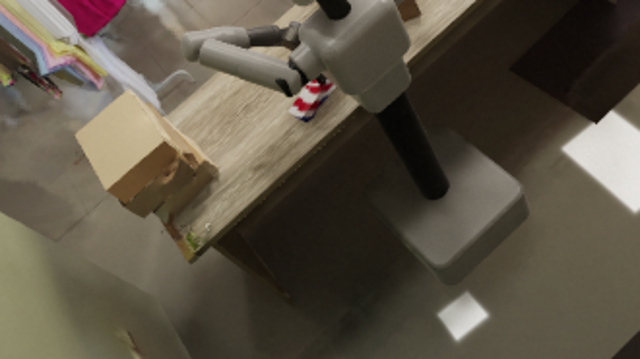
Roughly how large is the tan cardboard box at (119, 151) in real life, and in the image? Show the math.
Real span ≈ 25.1 cm
Endpoints: (96, 172), (157, 120)
Span in the image = √((157 - 96)² + (172 - 120)²) = 80 px
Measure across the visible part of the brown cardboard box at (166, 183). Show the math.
Real span ≈ 24.1 cm
Endpoints: (130, 210), (191, 166)
Span in the image = √((191 - 130)² + (210 - 166)²) = 75 px
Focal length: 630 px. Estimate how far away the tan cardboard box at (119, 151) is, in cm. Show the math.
Depth = focal length × real span / span in the image = 630 × 25.1 / 80 = 197.7 cm
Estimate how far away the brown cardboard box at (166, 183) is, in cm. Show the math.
Depth = focal length × real span / span in the image = 630 × 24.1 / 75 = 202.4 cm
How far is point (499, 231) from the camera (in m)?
2.451
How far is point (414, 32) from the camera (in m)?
2.239
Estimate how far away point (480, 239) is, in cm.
238.7
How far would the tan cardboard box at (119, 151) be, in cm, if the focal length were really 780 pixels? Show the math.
Depth = focal length × real span / span in the image = 780 × 25.1 / 80 = 244.7 cm
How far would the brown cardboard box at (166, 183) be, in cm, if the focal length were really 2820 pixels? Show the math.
Depth = focal length × real span / span in the image = 2820 × 24.1 / 75 = 906.2 cm
